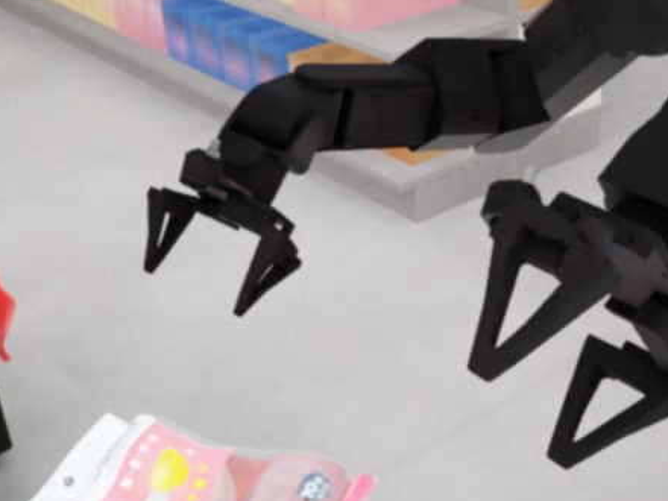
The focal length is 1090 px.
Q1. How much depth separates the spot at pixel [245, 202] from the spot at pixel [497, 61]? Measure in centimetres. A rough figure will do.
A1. Estimated 19 centimetres.

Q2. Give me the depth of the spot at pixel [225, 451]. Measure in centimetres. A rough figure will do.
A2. Roughly 87 centimetres.

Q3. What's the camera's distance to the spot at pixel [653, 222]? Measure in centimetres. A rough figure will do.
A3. It's 53 centimetres away.

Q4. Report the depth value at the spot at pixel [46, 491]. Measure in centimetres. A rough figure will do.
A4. About 91 centimetres from the camera.

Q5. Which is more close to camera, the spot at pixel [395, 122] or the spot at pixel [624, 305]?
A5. The nearer one is the spot at pixel [624, 305].

